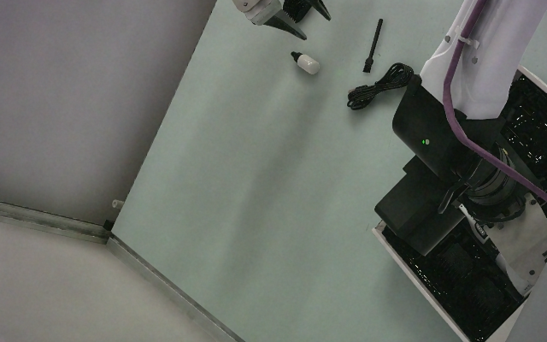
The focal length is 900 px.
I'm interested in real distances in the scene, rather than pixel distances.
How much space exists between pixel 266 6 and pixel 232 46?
15.00 inches

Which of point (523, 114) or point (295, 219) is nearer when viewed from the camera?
point (523, 114)

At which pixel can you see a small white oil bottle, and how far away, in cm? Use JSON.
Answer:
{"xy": [312, 69], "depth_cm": 133.6}

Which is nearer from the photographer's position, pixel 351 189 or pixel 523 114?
pixel 523 114

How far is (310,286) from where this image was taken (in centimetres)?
126.1

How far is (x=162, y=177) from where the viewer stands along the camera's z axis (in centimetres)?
151.7

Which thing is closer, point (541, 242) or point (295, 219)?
point (541, 242)

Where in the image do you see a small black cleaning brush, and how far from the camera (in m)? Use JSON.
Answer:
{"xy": [368, 65], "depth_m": 1.280}

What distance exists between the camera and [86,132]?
1525 millimetres

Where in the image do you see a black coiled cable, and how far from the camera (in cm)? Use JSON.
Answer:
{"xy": [368, 93], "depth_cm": 125.1}

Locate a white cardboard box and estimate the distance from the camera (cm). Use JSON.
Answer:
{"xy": [439, 308], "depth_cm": 105.2}

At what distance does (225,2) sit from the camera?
1517mm

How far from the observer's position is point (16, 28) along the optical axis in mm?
1371

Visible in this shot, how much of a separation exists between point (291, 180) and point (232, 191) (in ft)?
0.382

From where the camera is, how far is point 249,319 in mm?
1320

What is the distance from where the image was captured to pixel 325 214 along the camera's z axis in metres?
1.274

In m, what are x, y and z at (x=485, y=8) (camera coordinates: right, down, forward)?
(0.164, -0.125, 0.694)

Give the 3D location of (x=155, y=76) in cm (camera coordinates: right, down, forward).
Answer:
(-20.7, -16.5, 157.5)

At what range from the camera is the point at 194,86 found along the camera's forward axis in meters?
1.518

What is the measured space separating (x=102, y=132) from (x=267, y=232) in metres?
0.386

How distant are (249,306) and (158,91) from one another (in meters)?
0.464
